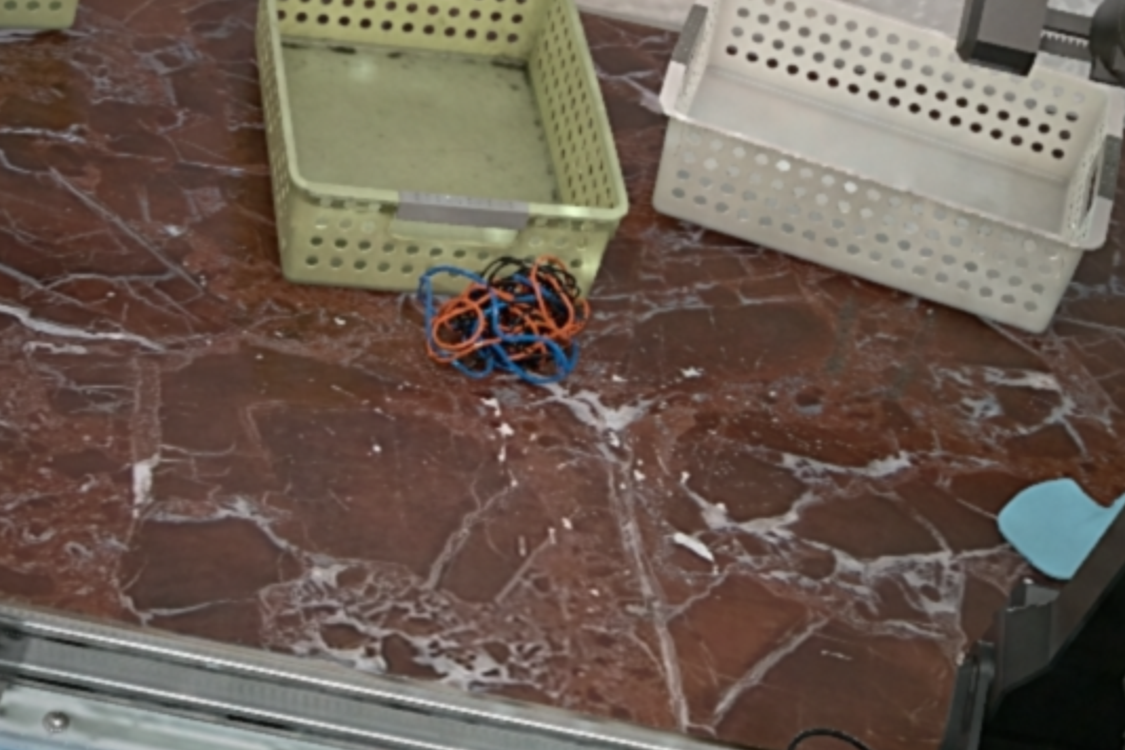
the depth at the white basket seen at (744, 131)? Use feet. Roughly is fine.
approximately 7 feet
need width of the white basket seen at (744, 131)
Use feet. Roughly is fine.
approximately 1 foot
